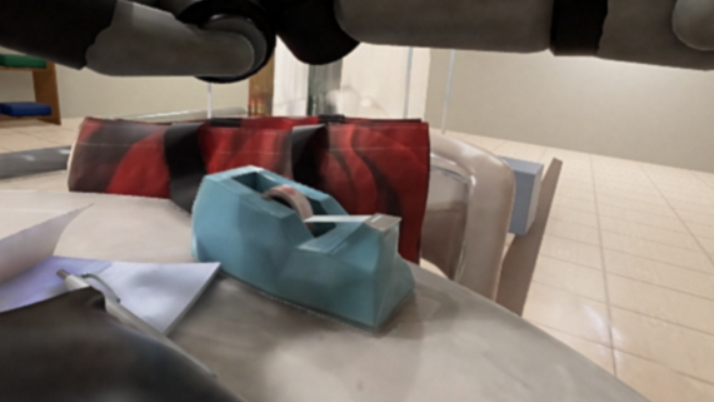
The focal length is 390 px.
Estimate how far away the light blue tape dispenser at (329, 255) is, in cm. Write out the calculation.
Actual size ≈ 16.7 cm
Edges: (192, 206), (415, 286)
Apparent size = √((415 - 192)² + (286 - 206)²) = 237 px
Depth = focal length × actual size / apparent size = 390 × 16.7 / 237 = 27.5 cm
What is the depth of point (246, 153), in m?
0.439
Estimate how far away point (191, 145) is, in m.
0.420
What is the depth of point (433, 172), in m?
0.577
